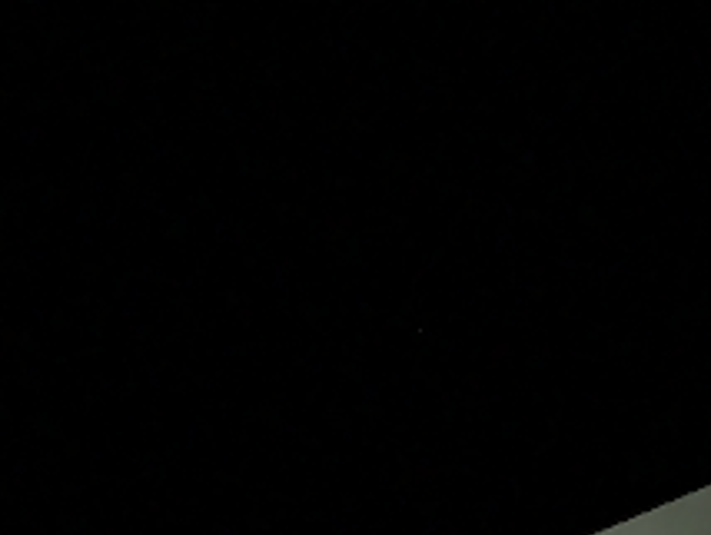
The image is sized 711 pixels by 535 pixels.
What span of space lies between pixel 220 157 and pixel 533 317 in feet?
1.850

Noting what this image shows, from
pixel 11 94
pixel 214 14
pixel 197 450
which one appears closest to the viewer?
pixel 11 94

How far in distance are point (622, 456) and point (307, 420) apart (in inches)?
26.23

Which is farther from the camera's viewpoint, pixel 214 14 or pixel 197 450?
pixel 197 450

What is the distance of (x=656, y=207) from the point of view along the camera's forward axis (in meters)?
1.336

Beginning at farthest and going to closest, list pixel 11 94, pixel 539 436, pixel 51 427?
pixel 539 436 → pixel 51 427 → pixel 11 94

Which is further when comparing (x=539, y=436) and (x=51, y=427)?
(x=539, y=436)

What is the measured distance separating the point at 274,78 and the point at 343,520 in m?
0.658

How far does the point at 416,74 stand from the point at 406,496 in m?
0.632

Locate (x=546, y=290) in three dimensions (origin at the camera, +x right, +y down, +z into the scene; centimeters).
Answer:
(27.1, 3.6, 129.0)

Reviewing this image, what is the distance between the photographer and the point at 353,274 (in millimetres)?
1105

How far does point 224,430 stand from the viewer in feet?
3.602

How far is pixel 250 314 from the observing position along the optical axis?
41.36 inches

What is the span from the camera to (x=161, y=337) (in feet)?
3.283

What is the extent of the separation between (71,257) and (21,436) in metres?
0.221

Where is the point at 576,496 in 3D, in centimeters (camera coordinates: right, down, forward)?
(37.6, 39.7, 153.0)

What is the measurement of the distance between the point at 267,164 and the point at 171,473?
1.341 feet

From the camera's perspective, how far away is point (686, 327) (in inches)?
58.64

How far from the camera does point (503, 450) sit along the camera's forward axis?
1.385 meters

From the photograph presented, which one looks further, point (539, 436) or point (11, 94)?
point (539, 436)

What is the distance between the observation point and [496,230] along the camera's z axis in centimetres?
119.6

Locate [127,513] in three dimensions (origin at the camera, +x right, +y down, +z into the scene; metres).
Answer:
(-0.287, 0.310, 1.073)

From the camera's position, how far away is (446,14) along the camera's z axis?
1.028m
